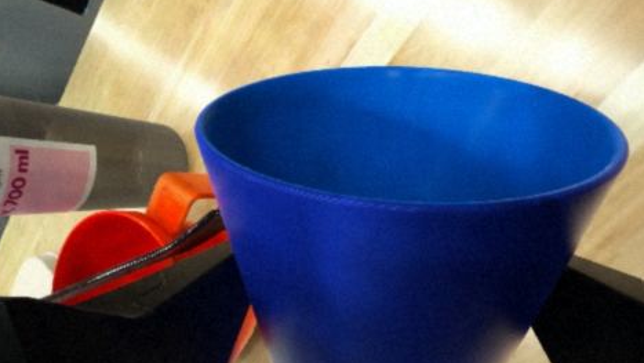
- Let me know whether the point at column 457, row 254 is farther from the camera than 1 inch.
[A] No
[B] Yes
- B
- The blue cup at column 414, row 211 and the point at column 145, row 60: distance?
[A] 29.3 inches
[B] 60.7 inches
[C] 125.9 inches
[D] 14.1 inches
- D
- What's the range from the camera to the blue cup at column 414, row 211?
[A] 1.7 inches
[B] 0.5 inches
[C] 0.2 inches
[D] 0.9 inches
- A
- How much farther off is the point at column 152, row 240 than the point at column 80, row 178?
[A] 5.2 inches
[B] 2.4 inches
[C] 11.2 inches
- B
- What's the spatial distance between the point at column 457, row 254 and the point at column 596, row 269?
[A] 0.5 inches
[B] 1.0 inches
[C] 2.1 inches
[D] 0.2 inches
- C
